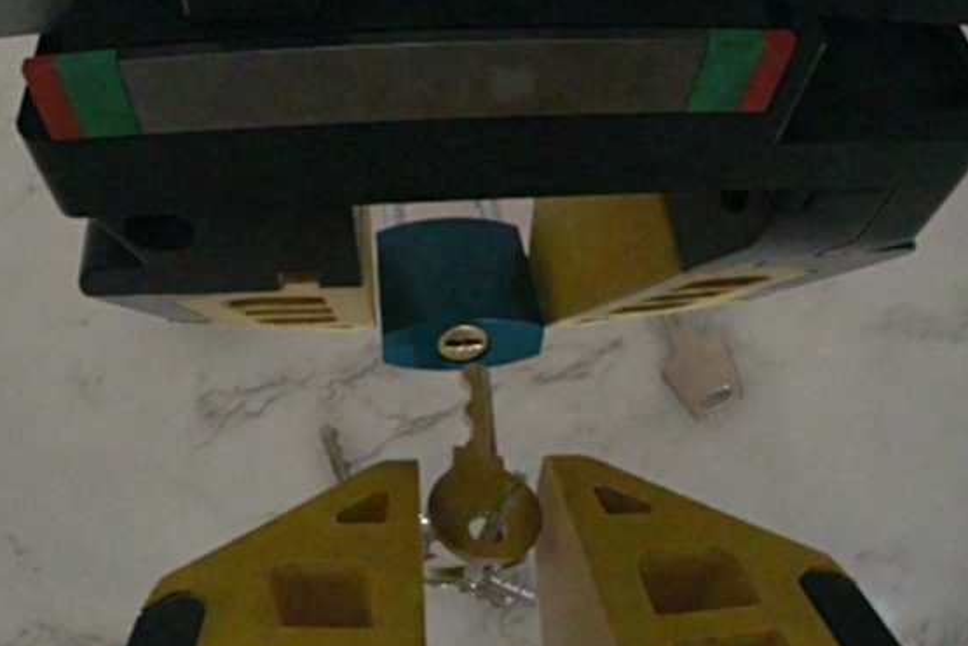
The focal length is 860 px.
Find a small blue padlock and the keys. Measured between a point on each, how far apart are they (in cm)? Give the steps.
Small blue padlock: pixel (445, 323), depth ≈ 12.4 cm
Keys: pixel (456, 493), depth ≈ 9.7 cm
Gap across the image ≈ 1.7 cm
Depth gap = 12.4 − 9.7 = 2.7 cm
Straight-line distance = √(gap across the image² + depth gap²) = √(1.7² + 2.7²) = 3.2 cm
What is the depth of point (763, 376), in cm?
24.1
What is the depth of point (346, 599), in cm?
8.2
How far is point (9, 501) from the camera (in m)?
0.23
